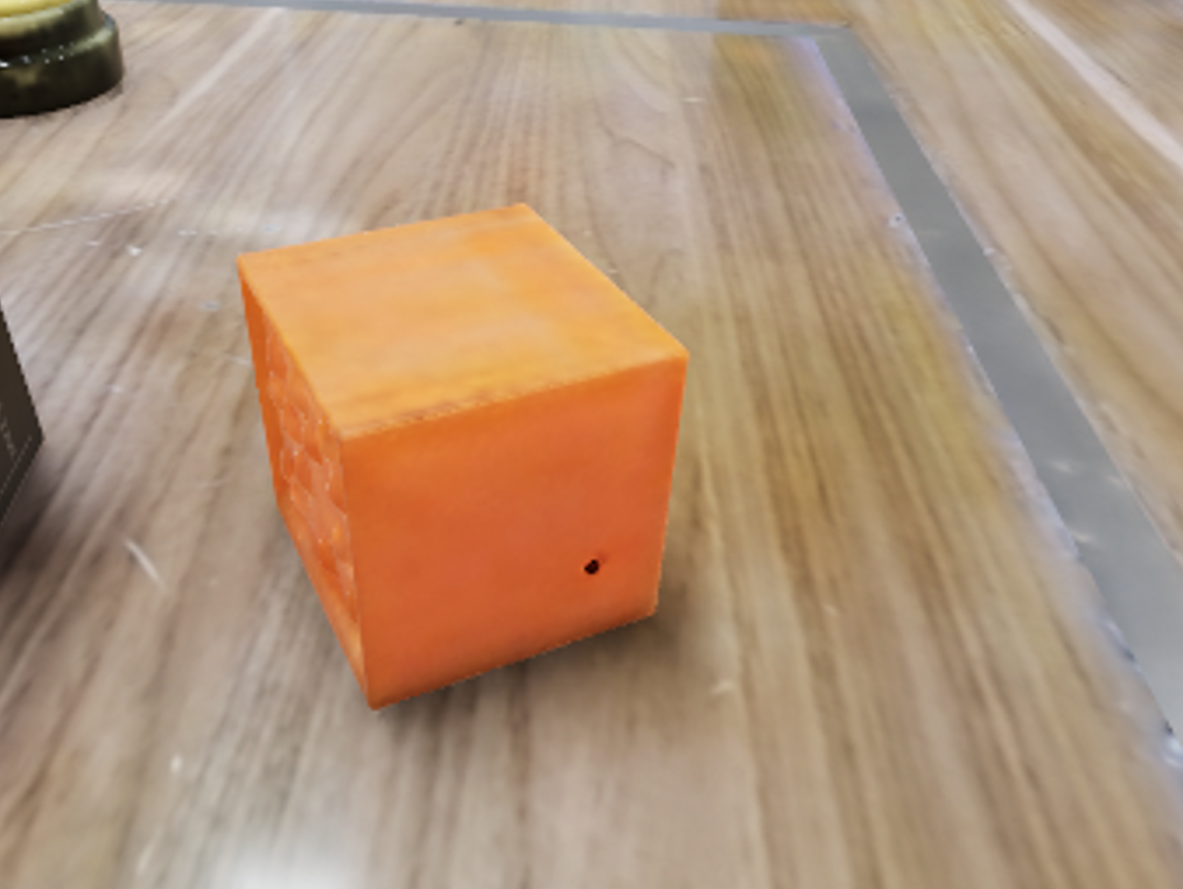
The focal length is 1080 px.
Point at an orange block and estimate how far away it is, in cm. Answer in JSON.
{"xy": [411, 379], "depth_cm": 14.8}
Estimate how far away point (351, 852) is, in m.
0.152
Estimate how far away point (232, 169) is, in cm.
33.9
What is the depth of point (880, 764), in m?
0.166
